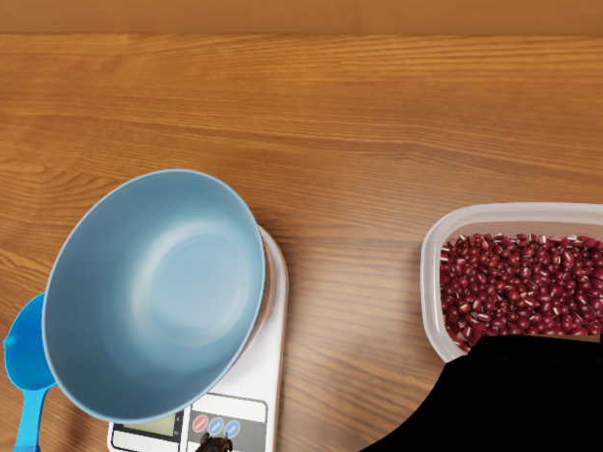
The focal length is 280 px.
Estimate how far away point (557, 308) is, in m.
0.183
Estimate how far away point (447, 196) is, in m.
0.270
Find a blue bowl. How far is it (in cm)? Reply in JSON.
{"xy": [126, 351], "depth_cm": 22.5}
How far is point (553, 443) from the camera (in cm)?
1.2
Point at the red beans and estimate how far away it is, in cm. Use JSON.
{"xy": [592, 247], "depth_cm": 19.6}
